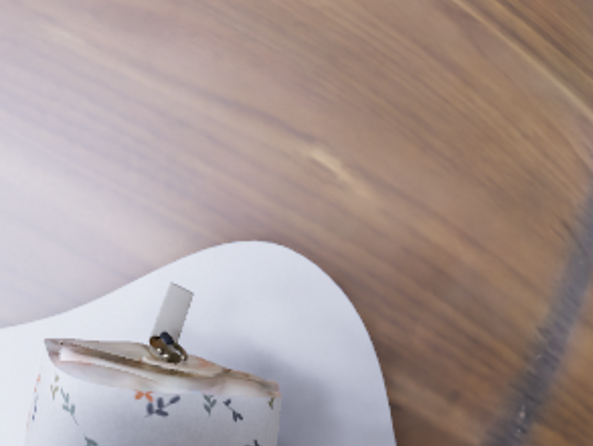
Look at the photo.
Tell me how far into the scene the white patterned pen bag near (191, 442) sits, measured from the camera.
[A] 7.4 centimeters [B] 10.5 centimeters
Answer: [B] 10.5 centimeters
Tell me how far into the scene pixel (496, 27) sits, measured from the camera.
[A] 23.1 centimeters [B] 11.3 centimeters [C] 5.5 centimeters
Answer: [A] 23.1 centimeters
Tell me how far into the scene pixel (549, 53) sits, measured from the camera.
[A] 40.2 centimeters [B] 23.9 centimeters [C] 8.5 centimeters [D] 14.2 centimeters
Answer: [B] 23.9 centimeters
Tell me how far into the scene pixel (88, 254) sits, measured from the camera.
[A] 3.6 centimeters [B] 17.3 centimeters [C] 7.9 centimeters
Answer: [B] 17.3 centimeters
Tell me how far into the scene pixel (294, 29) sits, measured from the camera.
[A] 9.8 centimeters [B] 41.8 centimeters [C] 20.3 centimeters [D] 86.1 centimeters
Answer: [C] 20.3 centimeters
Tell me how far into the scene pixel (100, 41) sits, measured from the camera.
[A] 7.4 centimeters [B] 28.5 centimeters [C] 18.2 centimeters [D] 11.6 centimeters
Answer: [C] 18.2 centimeters
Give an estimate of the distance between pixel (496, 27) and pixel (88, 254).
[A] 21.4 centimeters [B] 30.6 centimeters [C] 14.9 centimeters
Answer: [A] 21.4 centimeters
